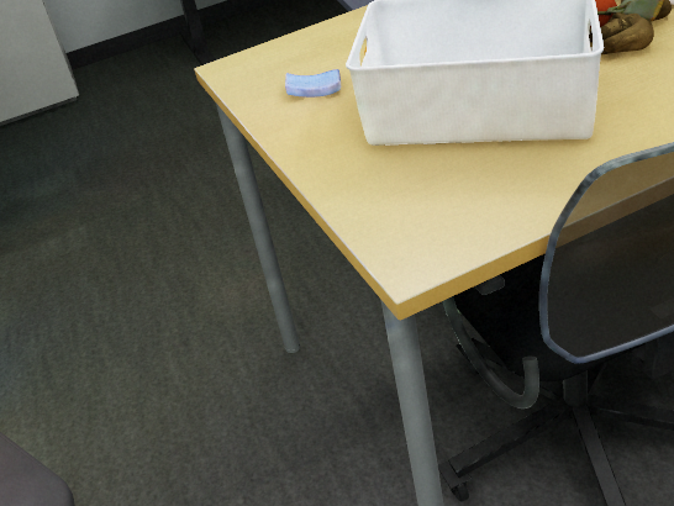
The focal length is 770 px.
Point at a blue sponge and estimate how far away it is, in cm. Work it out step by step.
Position in the image: (312, 84)
Edges: (285, 86), (340, 82)
Span in the image = √((340 - 285)² + (86 - 82)²) = 55 px
True span ≈ 10.8 cm
Distance from the camera = focal length · true span / span in the image = 770 · 10.8 / 55 = 151.2 cm
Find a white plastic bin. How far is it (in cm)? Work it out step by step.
Position in the image: (527, 89)
Edges: (345, 66), (599, 58)
Span in the image = √((599 - 345)² + (66 - 58)²) = 254 px
True span ≈ 38.0 cm
Distance from the camera = focal length · true span / span in the image = 770 · 38.0 / 254 = 115.2 cm
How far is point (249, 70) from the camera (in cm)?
167.1
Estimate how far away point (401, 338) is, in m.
1.105
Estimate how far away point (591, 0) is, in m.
1.238
